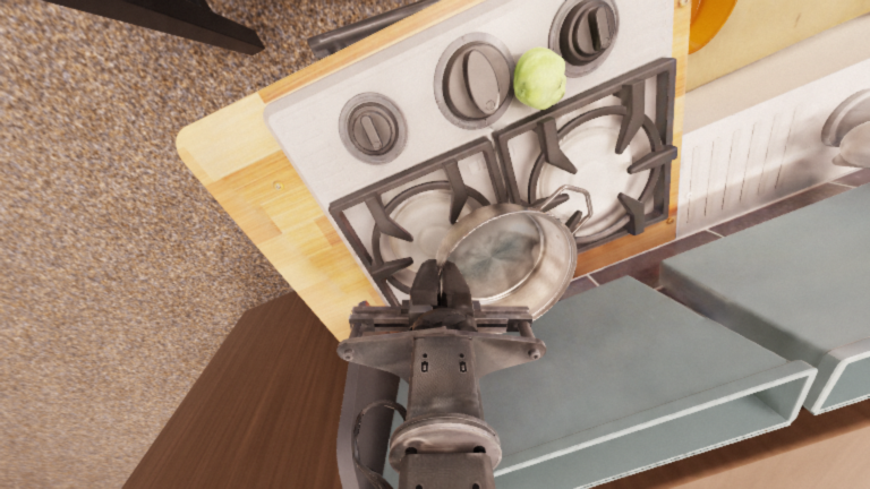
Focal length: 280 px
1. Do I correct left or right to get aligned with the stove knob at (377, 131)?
left
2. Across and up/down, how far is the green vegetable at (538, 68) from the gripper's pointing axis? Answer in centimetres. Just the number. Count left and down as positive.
[-5.9, -12.2]
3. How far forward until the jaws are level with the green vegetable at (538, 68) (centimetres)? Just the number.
4.2
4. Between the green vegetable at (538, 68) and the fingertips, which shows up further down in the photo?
the fingertips
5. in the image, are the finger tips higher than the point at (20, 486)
yes
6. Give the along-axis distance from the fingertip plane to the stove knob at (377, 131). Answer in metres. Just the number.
0.043
